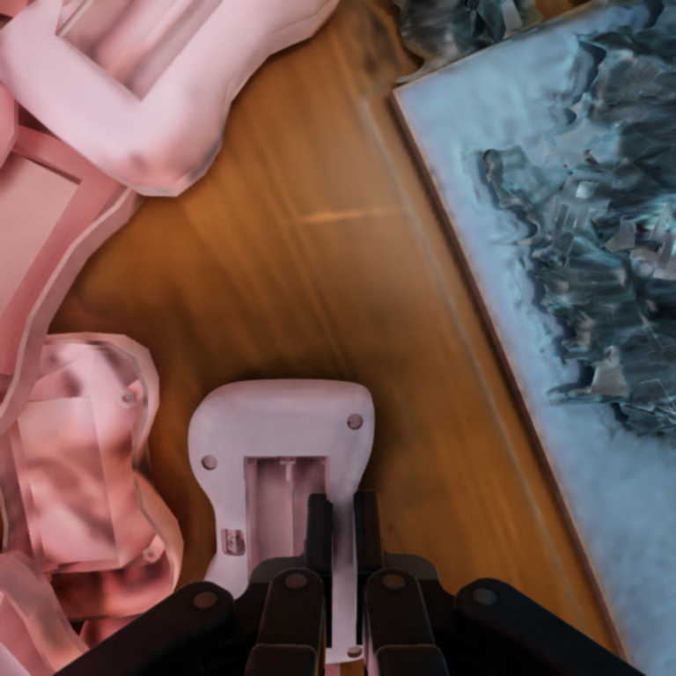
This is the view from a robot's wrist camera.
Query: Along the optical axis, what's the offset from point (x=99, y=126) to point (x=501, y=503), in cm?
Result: Approximately 5.5 centimetres
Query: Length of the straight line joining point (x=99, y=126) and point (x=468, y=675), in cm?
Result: Approximately 14.0 centimetres
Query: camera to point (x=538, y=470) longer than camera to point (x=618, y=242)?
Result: Yes
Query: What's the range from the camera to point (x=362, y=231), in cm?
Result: Approximately 16.8 centimetres
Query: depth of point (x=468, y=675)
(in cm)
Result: Approximately 11.5 centimetres
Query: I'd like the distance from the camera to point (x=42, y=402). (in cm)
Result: Approximately 16.3 centimetres
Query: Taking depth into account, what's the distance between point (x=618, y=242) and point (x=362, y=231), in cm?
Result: Approximately 6.8 centimetres
